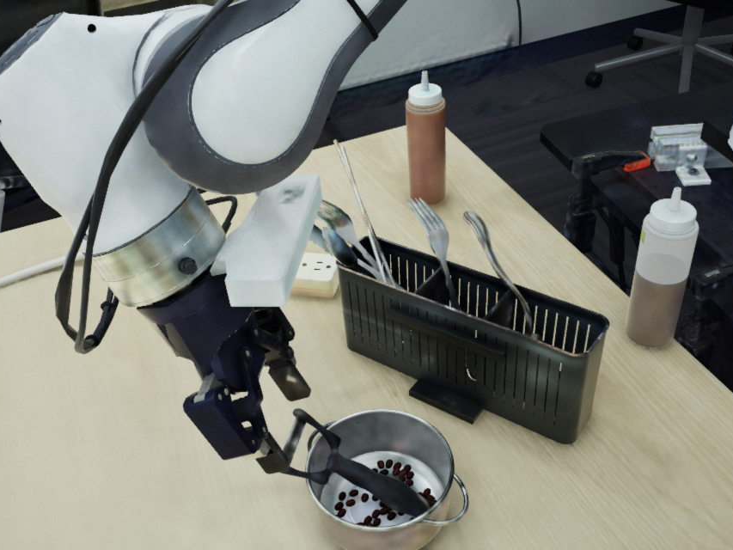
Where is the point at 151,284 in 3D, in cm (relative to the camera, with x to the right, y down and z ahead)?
(-14.1, 0.6, 52.3)

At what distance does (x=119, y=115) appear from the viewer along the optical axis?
1.597 feet

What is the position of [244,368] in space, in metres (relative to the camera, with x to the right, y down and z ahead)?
(-0.089, 0.068, 0.584)

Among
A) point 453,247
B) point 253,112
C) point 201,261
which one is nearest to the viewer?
point 253,112

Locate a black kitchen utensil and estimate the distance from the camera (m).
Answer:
(385, 488), 0.660 m

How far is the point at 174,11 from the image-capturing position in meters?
0.503

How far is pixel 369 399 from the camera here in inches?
30.98

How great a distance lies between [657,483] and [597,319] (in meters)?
0.148

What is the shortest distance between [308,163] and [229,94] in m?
0.739

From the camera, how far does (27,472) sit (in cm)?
74.3

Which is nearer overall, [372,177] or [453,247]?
[453,247]

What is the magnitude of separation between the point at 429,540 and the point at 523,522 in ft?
0.273

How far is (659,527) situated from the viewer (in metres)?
0.656

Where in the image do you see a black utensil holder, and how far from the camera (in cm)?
(456, 395), 77.3 cm

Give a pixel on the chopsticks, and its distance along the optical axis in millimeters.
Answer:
(364,216), 801 millimeters

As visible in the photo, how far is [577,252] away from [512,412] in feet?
0.916

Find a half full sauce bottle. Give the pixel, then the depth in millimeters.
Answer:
(657,326), 794 millimeters

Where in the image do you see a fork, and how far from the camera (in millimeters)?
[435,231], 762 millimeters

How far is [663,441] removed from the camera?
0.724m

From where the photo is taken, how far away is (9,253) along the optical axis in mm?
1024

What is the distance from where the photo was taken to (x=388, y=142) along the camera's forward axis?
3.872 feet

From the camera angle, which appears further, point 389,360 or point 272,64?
point 389,360
